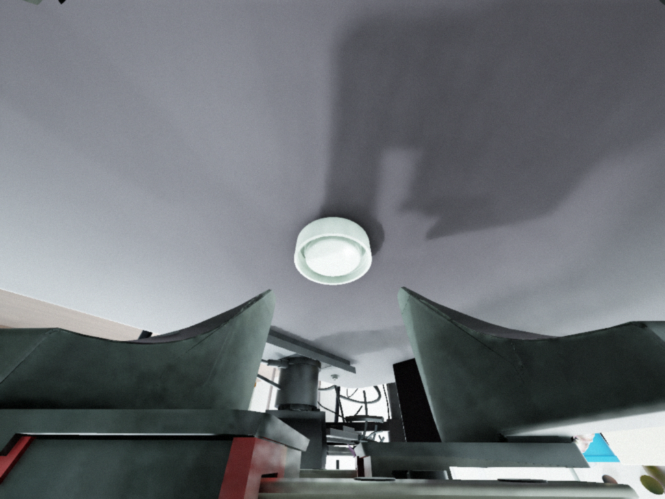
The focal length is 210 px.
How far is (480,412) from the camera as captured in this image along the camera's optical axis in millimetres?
69

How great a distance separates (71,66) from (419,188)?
0.191m

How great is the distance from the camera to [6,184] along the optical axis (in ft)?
0.465

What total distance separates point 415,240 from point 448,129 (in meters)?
0.084

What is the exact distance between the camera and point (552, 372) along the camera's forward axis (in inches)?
1.80

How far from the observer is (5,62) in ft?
0.321

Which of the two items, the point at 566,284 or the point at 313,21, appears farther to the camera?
the point at 566,284

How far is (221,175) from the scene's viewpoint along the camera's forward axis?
0.136 meters

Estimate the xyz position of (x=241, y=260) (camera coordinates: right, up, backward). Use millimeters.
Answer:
(-84, -10, -196)

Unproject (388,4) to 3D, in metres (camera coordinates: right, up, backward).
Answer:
(0.022, 0.098, -0.085)

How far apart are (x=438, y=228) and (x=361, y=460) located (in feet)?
0.487

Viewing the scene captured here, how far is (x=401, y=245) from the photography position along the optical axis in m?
0.181

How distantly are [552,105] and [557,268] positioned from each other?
0.166m

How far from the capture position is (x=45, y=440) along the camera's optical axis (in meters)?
0.026

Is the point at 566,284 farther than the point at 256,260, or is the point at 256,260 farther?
the point at 566,284

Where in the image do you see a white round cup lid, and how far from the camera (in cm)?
(326,242), 15.4 cm

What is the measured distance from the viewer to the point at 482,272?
0.207 meters

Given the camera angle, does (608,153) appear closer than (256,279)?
Yes
